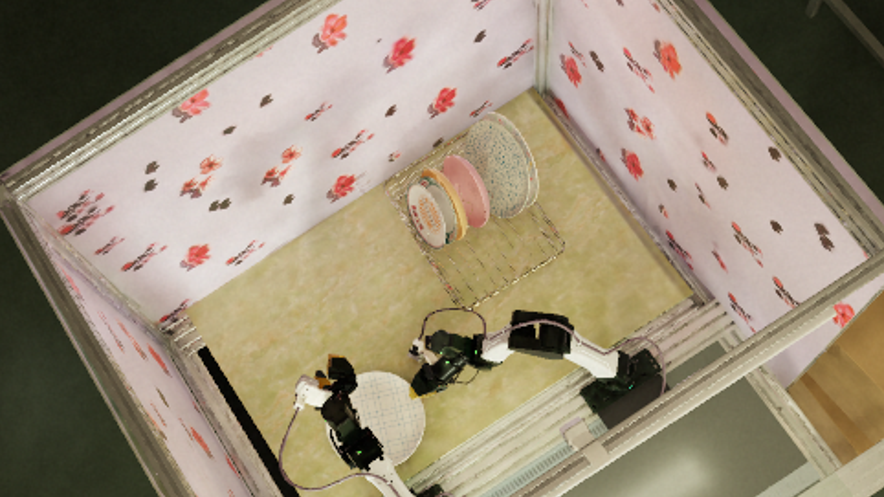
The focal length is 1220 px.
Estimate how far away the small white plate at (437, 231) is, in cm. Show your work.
True size: about 17.6 cm
Edges: (415, 183), (437, 249)
Size in the image = sqrt((437 - 415)^2 + (249 - 183)^2) = 70 px
Distance from the camera = focal length * true size / size in the image = 1220 * 17.6 / 70 = 306.7 cm
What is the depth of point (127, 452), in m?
3.943
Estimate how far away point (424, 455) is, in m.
3.026
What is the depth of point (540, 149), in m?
3.189
